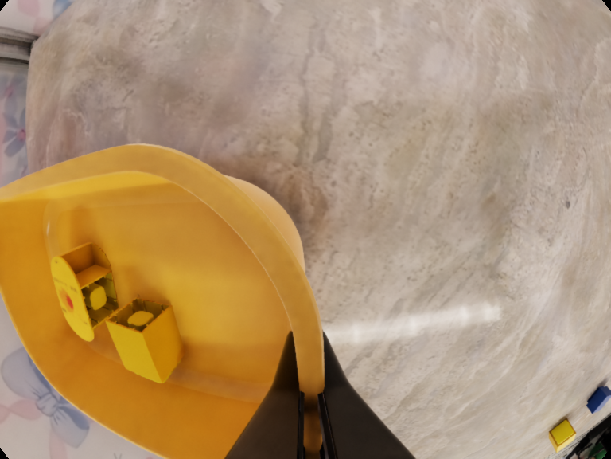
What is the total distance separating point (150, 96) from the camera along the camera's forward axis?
0.368 ft

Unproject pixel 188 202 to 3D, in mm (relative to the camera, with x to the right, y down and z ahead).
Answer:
(-58, -13, 119)

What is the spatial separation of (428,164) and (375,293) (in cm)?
6.9

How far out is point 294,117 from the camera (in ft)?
0.357

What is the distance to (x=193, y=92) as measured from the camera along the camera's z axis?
0.110m

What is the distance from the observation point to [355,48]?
9.7cm

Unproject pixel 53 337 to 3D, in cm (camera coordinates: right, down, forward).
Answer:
(-22.2, 9.5, 13.5)

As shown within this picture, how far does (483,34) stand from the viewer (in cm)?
8.4

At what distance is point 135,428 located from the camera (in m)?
0.107

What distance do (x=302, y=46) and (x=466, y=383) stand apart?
0.231 m

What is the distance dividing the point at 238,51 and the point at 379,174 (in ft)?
0.298

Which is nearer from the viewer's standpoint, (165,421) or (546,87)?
(546,87)

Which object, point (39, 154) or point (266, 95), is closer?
point (266, 95)

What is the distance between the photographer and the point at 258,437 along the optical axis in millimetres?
43

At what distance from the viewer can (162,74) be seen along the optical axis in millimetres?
108

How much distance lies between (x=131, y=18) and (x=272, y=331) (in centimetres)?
21.3

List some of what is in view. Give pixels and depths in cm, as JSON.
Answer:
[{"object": "yellow toy brick", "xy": [133, 333], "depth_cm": 10.9}]
